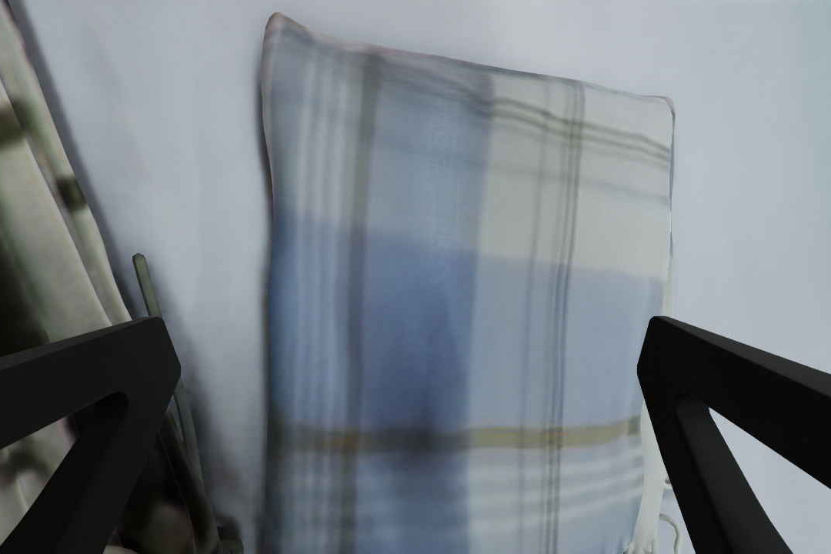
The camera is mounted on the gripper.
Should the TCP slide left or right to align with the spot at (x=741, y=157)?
right
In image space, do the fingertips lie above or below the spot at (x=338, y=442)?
above
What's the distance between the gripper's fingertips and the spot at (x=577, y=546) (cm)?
16.1 centimeters
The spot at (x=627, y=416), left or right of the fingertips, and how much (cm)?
right by 9.3 centimeters
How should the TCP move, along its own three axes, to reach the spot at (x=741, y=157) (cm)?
right by 20.0 centimeters, down by 2.1 centimeters, forward by 22.0 centimeters
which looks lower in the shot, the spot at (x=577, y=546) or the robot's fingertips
the spot at (x=577, y=546)
